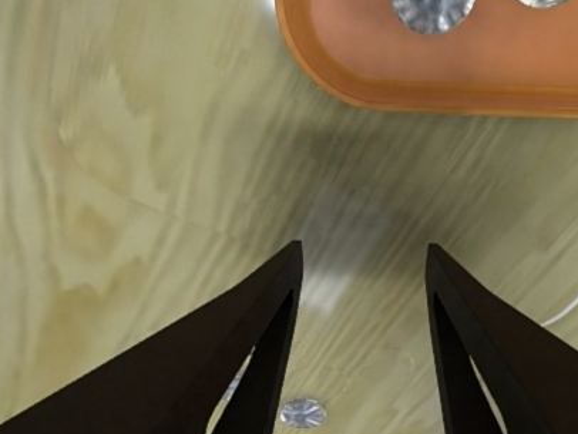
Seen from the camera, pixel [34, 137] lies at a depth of 147 mm.
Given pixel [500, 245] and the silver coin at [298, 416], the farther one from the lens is the silver coin at [298, 416].
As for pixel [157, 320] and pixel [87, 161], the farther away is pixel [157, 320].
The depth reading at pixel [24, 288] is 197 mm.
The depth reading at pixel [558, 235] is 122 mm.
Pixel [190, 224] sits 157 mm from the camera.
